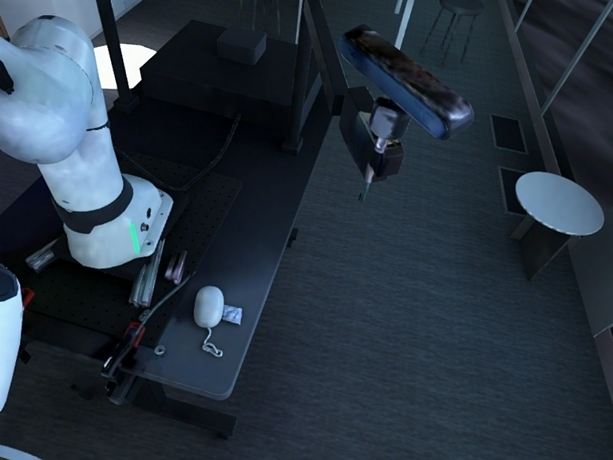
Distance of the white mouse at pixel <203, 304> from the lens? Use inches.
=> The camera is 30.5 inches from the white mouse at pixel <203, 304>.
Distance of the surface at <49, 327> from the lens? Use inches.
=> The camera is 29.2 inches from the surface at <49, 327>.
Distance of the surface at <135, 252> from the lens? Use inches.
=> The camera is 30.8 inches from the surface at <135, 252>.
Distance of the surface at <226, 369> from the lens? Use inches.
=> The camera is 28.8 inches from the surface at <226, 369>.
Distance of the surface at <148, 122> from the lens? Use inches.
=> The camera is 45.2 inches from the surface at <148, 122>.
Distance of the surface at <224, 364> from the lens? Use inches.
=> The camera is 29.0 inches from the surface at <224, 364>.
How much distance separates the camera from the surface at <276, 180>? Use inches.
=> I'd say 41.6 inches.
